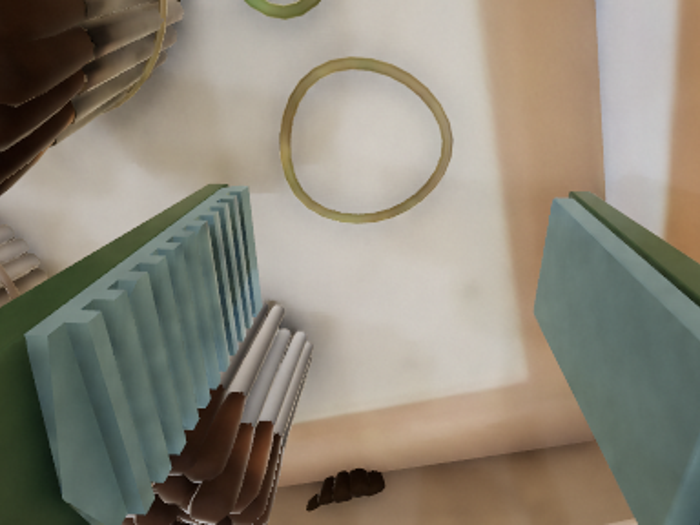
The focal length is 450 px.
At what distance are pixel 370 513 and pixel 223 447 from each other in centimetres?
8.7

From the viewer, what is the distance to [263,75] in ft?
0.36

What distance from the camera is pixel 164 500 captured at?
3.58 inches

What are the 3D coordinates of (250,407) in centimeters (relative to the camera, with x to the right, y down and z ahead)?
(-2.3, 3.4, 10.7)

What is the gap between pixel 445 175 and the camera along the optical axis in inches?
4.60

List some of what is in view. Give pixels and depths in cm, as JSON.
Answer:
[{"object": "olive rubber band", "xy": [287, 164], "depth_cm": 11.7}]

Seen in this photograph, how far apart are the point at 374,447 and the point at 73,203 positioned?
0.406 feet

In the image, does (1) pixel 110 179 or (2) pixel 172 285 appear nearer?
(2) pixel 172 285

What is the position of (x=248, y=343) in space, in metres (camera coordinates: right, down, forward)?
(-0.026, 0.021, 0.122)

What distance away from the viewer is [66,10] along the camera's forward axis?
7.0cm

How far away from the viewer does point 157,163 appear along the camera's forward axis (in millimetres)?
124

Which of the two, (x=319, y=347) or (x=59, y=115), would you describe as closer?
(x=59, y=115)

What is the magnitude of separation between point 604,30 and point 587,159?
2.9cm

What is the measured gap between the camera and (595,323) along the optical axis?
5.6cm

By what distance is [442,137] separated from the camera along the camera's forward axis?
0.11 metres

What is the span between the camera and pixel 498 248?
0.12 m

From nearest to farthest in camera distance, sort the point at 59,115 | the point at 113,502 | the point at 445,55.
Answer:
1. the point at 113,502
2. the point at 59,115
3. the point at 445,55

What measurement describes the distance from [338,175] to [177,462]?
0.07m
